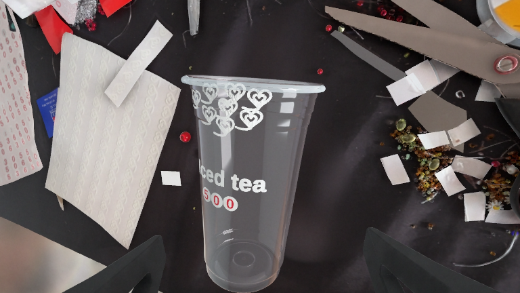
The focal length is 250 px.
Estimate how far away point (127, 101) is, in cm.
25.3
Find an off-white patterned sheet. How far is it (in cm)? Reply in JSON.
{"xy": [127, 137], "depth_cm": 26.3}
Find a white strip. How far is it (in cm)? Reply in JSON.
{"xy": [160, 32], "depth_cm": 22.7}
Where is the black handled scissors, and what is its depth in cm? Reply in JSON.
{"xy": [451, 41], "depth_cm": 14.9}
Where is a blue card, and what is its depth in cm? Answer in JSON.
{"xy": [44, 106], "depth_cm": 30.2}
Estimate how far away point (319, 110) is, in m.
0.192
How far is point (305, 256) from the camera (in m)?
0.216
